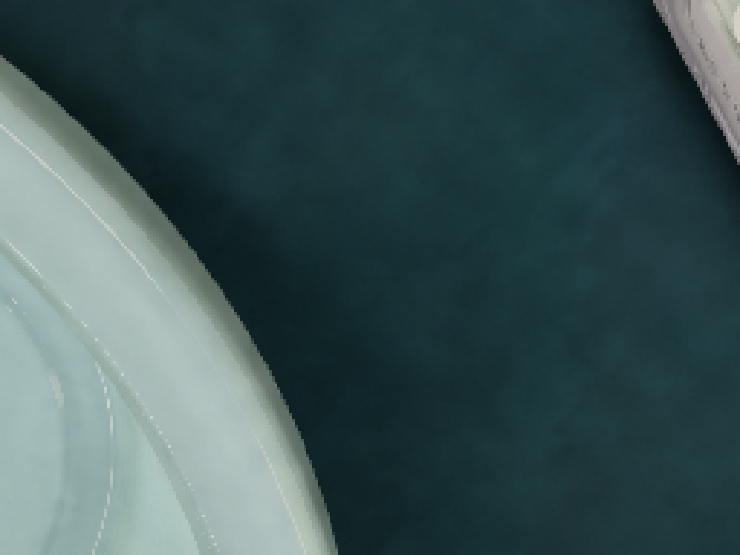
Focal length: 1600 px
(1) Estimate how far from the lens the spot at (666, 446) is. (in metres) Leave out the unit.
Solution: 0.308
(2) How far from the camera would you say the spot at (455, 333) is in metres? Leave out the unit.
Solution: 0.297
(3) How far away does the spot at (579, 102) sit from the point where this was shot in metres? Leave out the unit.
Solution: 0.282
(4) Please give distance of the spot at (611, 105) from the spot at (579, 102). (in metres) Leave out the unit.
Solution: 0.006
